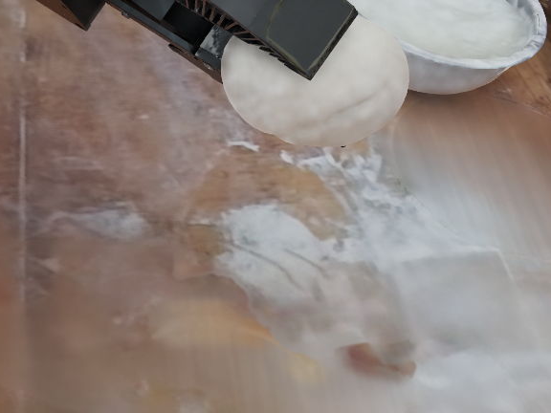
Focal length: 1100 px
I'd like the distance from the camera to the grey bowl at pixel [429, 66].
669 millimeters
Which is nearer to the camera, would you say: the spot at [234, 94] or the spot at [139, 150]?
the spot at [234, 94]
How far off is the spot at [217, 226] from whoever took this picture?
585 millimeters
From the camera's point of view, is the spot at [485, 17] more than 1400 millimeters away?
no
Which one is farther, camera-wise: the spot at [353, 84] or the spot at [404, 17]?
the spot at [404, 17]
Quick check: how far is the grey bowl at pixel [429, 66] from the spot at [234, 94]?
336 millimeters
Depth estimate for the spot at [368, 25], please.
351 millimeters
